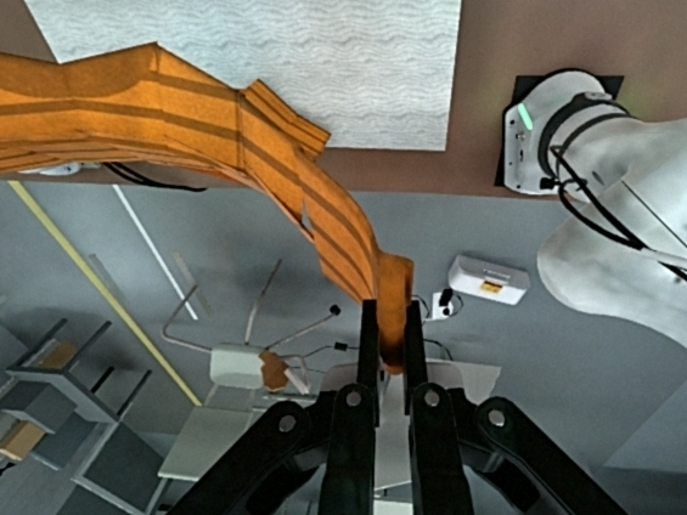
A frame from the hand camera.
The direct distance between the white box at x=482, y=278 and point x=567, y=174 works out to 127 cm.
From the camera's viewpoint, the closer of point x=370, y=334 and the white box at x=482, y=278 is point x=370, y=334.
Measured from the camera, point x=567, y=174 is 40 cm away.
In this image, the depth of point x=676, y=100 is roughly 49 cm.
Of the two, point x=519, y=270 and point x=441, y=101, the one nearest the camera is point x=441, y=101.
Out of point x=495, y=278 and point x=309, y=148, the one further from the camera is point x=495, y=278.
